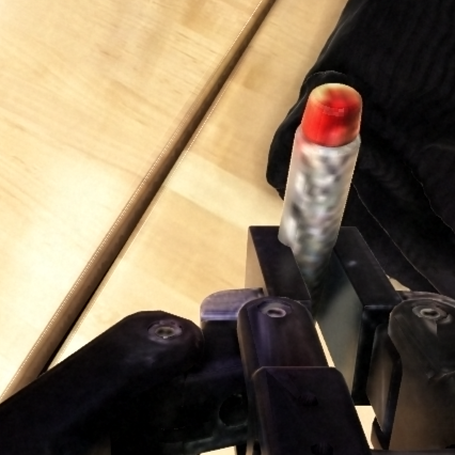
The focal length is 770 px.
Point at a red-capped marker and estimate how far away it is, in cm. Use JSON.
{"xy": [316, 190], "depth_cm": 14.2}
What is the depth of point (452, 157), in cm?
39.7
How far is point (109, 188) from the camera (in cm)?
47.6
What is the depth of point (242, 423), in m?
0.13
